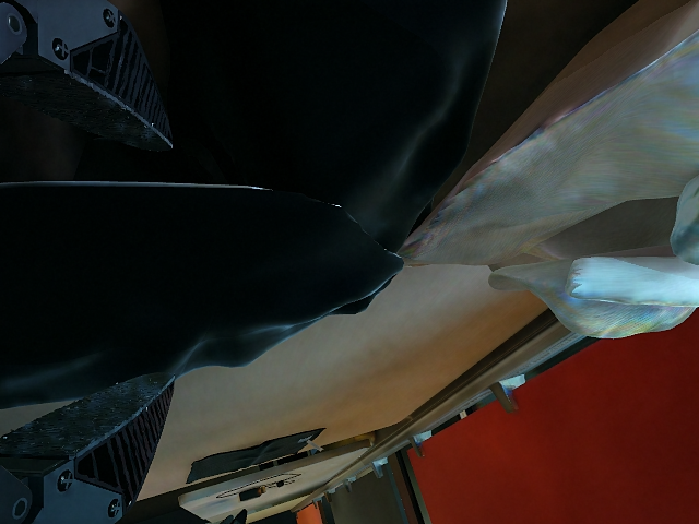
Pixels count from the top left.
[request] how far sideways is the point at (450, 198) from the tool tip
Round it. Say it as you would aloud.
[reply] Right: five inches.
[request] I'd like the distance from the camera to the point at (110, 158). Round it. Say it as you would aloud.
[reply] Nine inches.
[request] Left or right of the claw is the point at (110, 158)?
[reply] Left.
[request] Gripper needs to face the point at (212, 104). What's the shift across and up/down? Round it. Say it as you would aloud.
[reply] Right: zero inches and up: three inches.
[request] Looking through the gripper camera, what's the vertical distance between the gripper's aim line and the point at (110, 158)? Round it. Say it as you would aloud.
[reply] Up: two inches.
[request] Is it an upward or downward move in the gripper's image to point at the point at (450, 198)?
[reply] Up.
